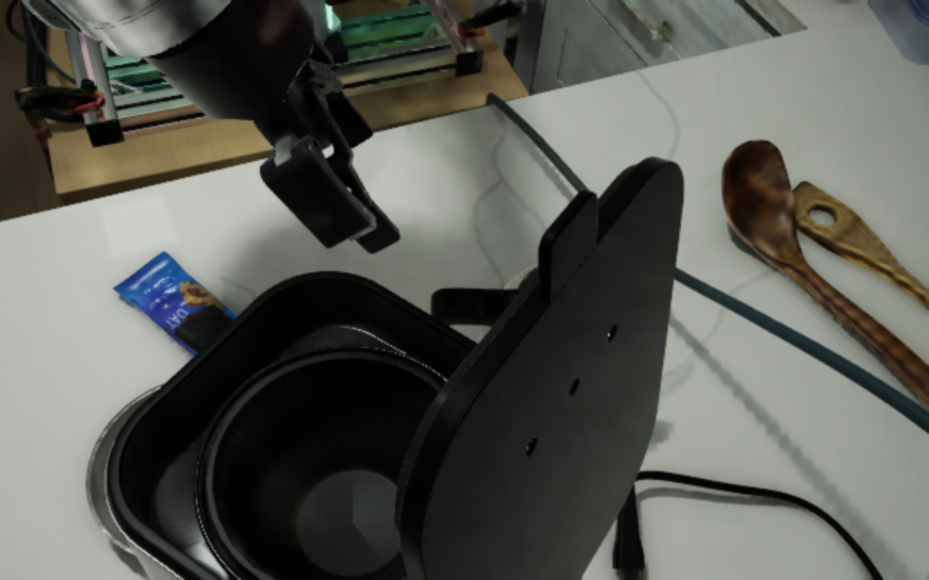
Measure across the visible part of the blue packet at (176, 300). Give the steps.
Real span ≈ 4.5 cm
Edges: (156, 323), (194, 280)
Span in the image = √((194 - 156)² + (323 - 280)²) = 57 px
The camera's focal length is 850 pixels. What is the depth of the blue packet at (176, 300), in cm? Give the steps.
Depth = focal length × real span / span in the image = 850 × 4.5 / 57 = 67.1 cm
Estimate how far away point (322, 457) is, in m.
0.386
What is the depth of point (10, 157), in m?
2.013
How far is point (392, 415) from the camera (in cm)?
38.3
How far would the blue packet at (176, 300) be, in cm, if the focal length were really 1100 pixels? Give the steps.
Depth = focal length × real span / span in the image = 1100 × 4.5 / 57 = 86.8 cm
